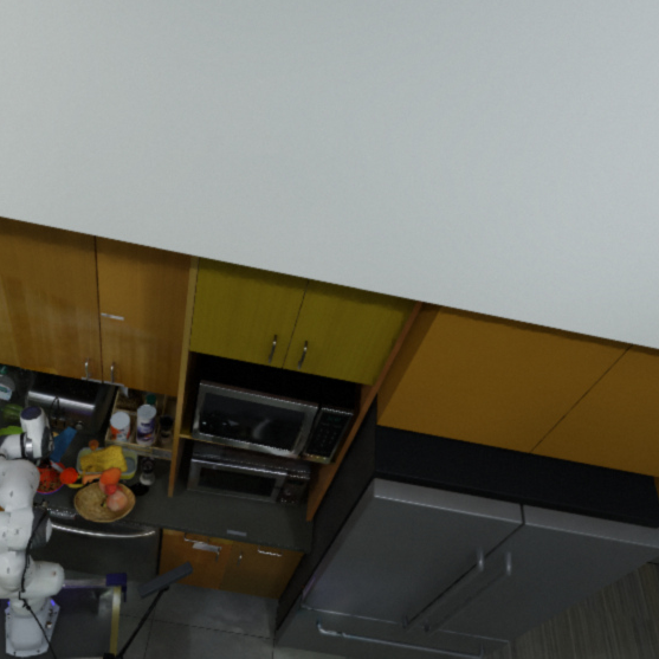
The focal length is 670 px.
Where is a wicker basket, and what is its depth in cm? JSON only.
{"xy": [91, 509], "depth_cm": 265.6}
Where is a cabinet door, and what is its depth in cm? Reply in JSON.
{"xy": [260, 577], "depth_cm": 309.9}
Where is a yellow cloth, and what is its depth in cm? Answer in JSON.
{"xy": [109, 457], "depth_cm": 273.5}
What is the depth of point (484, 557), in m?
2.17
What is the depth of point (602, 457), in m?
2.00
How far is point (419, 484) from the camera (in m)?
2.00
